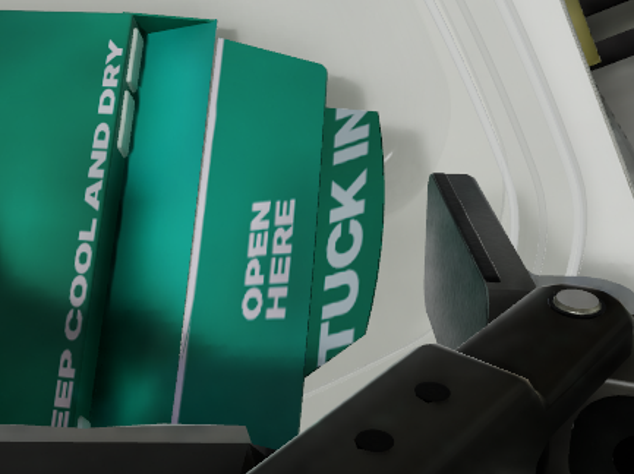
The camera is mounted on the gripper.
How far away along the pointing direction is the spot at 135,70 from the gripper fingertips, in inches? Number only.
1.6

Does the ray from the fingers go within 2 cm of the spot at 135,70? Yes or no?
Yes

